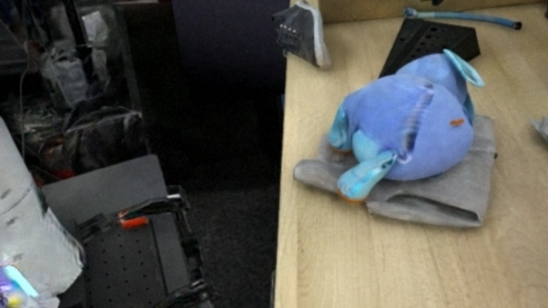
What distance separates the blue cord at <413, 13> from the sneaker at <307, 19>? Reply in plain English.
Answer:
That's roughly 25.5 centimeters.
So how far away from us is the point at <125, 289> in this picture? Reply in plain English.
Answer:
73.3 centimeters.
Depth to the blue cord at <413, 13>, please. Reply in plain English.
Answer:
Roughly 107.3 centimeters.
